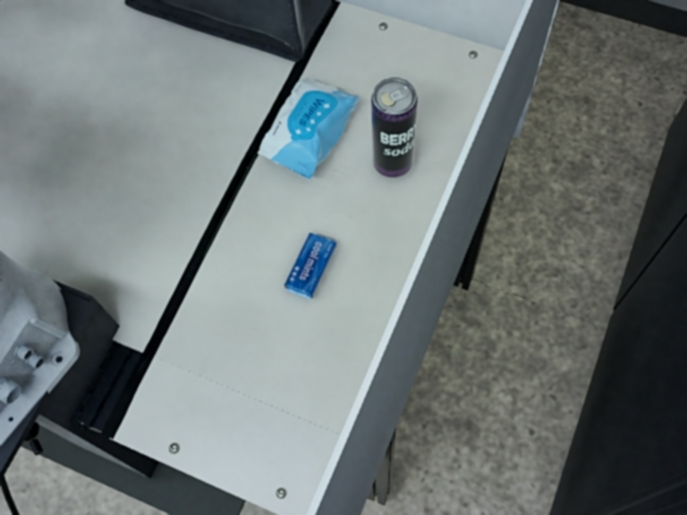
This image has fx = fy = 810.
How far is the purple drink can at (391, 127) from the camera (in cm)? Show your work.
Physical size ≈ 5.5 cm
Edge pixels: (371, 127), (415, 127)
Apparent size = 415 − 371 = 44 px
Distance from the camera = focal length × physical size ÷ apparent size = 810 × 5.5 ÷ 44 = 101.2 cm
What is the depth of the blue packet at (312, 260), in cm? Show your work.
Physical size ≈ 8.0 cm
Edge pixels: (297, 293), (323, 237)
Apparent size = √((323 − 297)² + (293 − 237)²) = 62 px
Distance from the camera = focal length × physical size ÷ apparent size = 810 × 8.0 ÷ 62 = 104.5 cm
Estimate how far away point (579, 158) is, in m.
2.004
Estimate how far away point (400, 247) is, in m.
1.053
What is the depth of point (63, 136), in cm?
114.5
